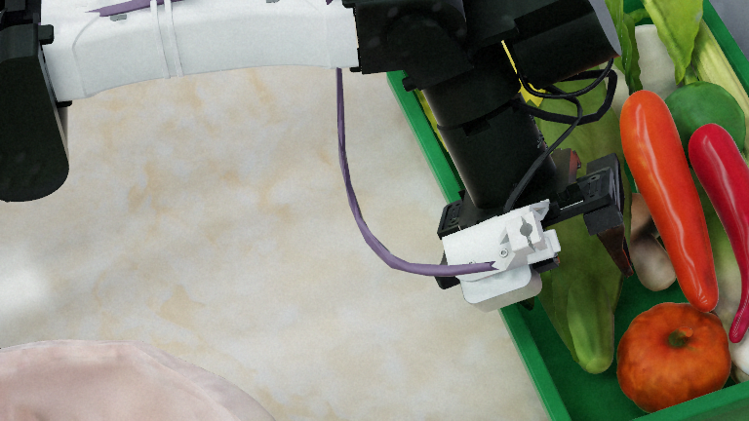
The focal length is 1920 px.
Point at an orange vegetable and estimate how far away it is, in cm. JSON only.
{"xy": [682, 222], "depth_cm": 127.8}
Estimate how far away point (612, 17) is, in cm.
137.7
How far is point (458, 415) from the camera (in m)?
1.30
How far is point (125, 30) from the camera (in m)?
1.09
